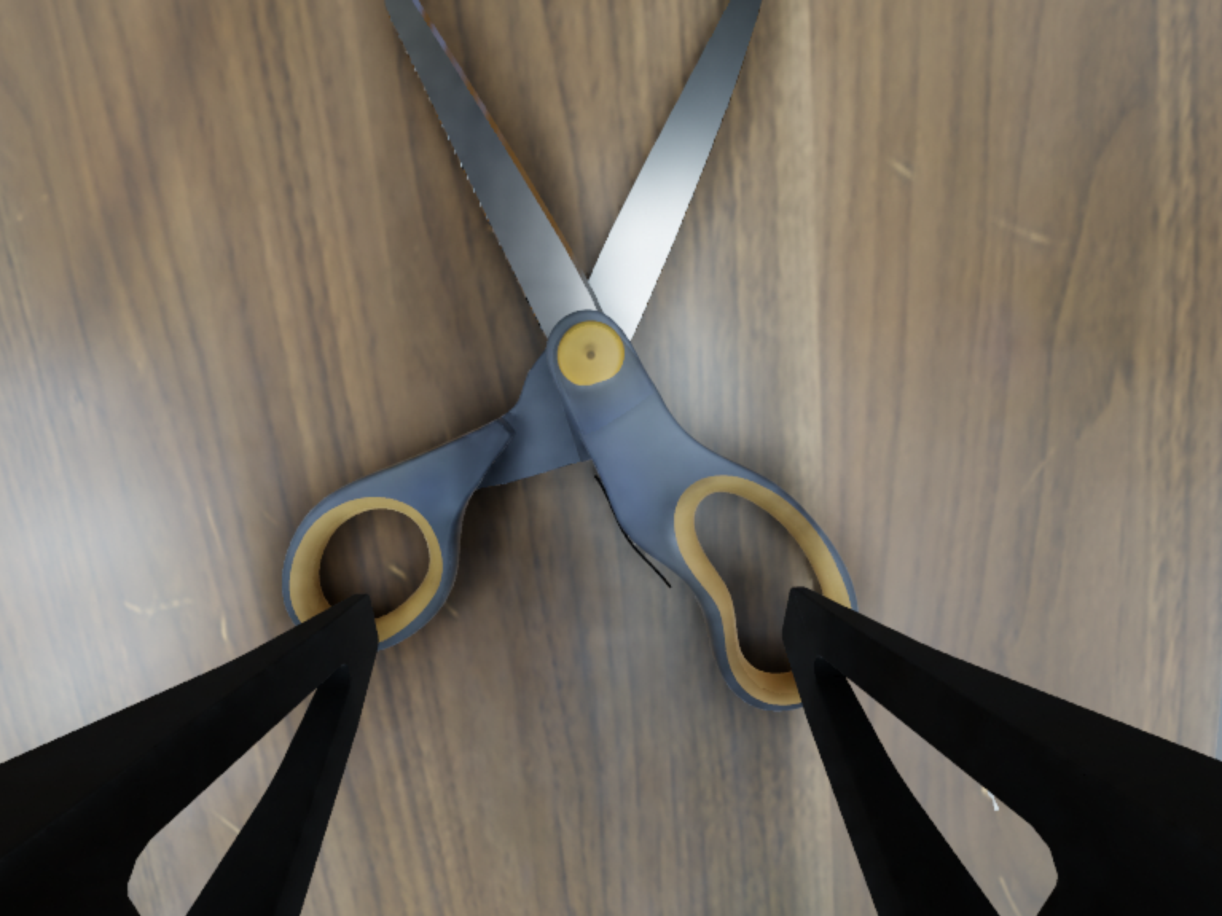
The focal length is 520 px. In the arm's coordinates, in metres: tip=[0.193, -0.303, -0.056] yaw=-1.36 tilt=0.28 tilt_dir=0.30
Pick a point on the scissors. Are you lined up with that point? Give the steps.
Scissors: at (582, 325)
Going straight down, the gripper lands at: (580, 567)
Offset right in the picture ≈ 0.001 m
Offset up in the picture ≈ 0.063 m
Picture right, in the arm's axes = (cos(yaw), sin(yaw)) = (cos(-1.36), sin(-1.36)) = (0.209, -0.978)
Picture up, in the arm's axes = (-sin(yaw), cos(yaw)) = (0.978, 0.209)
Move = offset right × picture right + offset up × picture up = 0.001 × (0.209, -0.978) + 0.063 × (0.978, 0.209) = (0.062, 0.012) m
Target = tip + move = (0.193, -0.303) + (0.062, 0.012) = (0.255, -0.291) m
Length of the move = √(0.062² + 0.012²) = 0.063 m
Lined up (within 0.02 m)? 0.063 ≥ 0.02, so no
